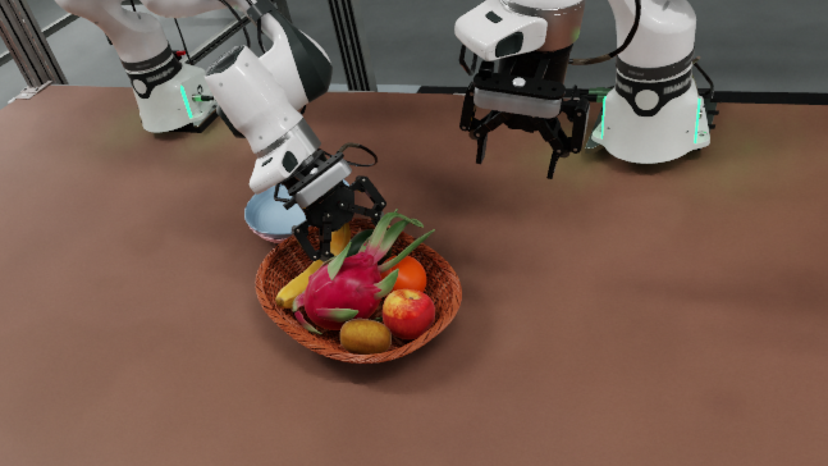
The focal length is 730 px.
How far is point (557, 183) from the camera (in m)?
1.259
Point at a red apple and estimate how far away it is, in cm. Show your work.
Location: (406, 305)
Opposite edges: (382, 314), (434, 314)
Apparent size = 434 - 382 = 52 px
True size ~ 7.2 cm
Distance from the camera = focal length * true size / apparent size = 730 * 7.2 / 52 = 101.1 cm
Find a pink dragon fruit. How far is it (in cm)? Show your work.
Location: (361, 283)
Opposite edges: (327, 328), (395, 210)
Apparent size = sqrt((395 - 327)**2 + (328 - 210)**2) = 136 px
True size ~ 19.5 cm
Distance from the camera = focal length * true size / apparent size = 730 * 19.5 / 136 = 104.7 cm
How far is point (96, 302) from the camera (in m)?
1.294
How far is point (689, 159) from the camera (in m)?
1.230
